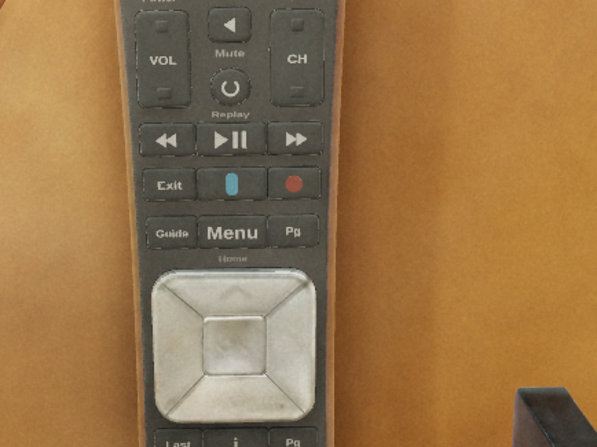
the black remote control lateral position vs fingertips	Left 7 millimeters
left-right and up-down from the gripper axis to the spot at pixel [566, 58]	Right 70 millimeters, up 44 millimeters
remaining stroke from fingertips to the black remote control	50 millimeters
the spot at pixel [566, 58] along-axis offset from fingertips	79 millimeters
